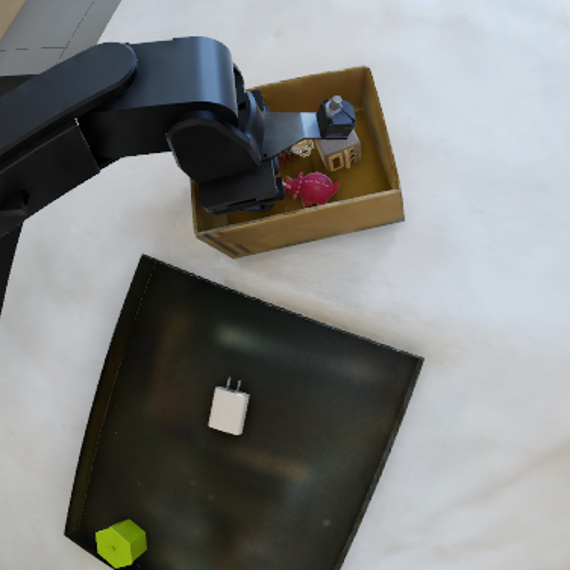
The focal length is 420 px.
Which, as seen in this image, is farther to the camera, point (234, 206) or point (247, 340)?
point (247, 340)

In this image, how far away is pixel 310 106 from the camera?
0.43m

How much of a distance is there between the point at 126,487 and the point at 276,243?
1.155 ft

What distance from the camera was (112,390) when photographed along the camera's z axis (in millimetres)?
485

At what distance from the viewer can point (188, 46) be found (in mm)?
243

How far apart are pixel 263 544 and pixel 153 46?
486 mm

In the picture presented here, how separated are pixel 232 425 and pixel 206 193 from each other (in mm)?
238

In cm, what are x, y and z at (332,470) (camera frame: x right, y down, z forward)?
(4.6, 19.6, 41.7)

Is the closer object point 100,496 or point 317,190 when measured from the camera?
point 317,190

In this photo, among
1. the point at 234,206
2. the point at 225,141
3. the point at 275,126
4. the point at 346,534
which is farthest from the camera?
the point at 346,534

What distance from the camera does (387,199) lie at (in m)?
0.36

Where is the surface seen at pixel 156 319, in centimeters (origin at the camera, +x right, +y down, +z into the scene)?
(-15.1, 4.1, 48.5)

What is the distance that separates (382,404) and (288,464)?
0.12m

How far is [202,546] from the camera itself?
434 millimetres

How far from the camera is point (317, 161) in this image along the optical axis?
0.45m

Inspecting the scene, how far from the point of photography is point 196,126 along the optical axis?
246mm

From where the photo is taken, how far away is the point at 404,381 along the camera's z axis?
415 millimetres
